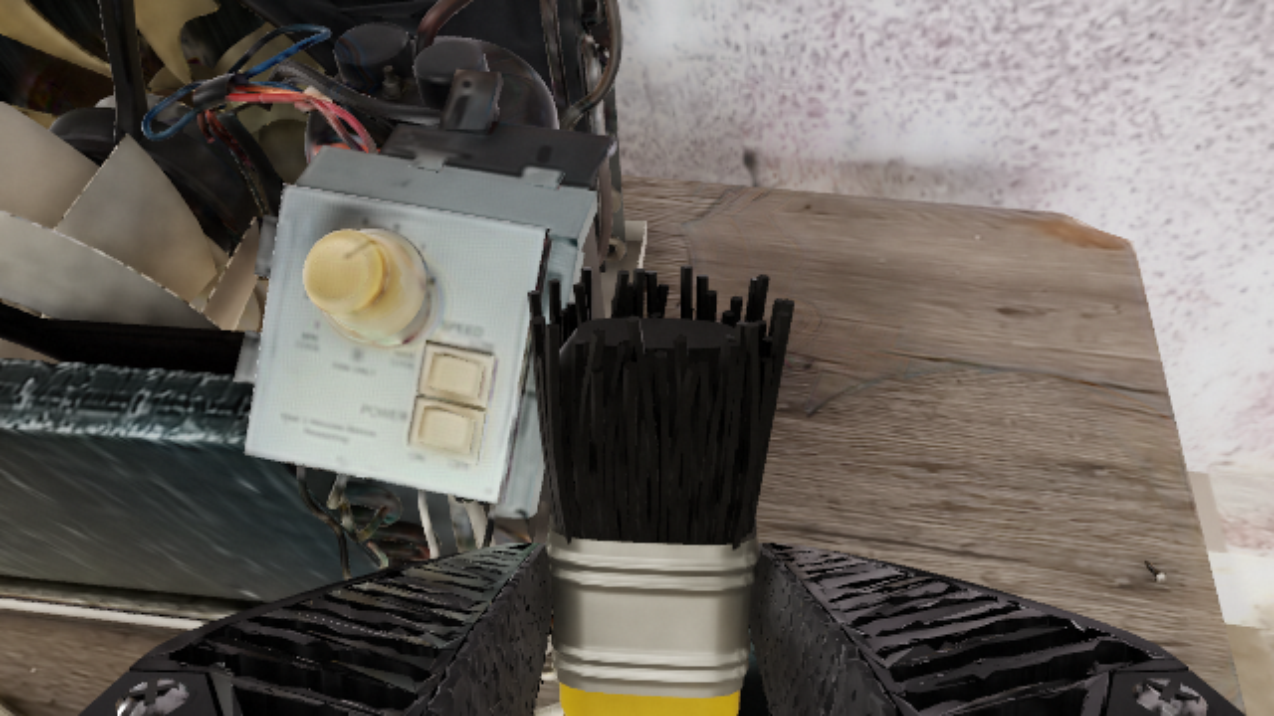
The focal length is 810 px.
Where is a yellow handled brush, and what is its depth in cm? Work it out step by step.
Pixel: (645, 412)
Endpoints: (547, 490), (759, 490)
Size in the image = 759 - 547 = 212 px
Actual size: about 2.5 cm
Depth = focal length * actual size / size in the image = 810 * 2.5 / 212 = 9.6 cm
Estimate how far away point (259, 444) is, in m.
0.252
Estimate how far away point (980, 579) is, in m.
0.469
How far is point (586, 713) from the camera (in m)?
0.113
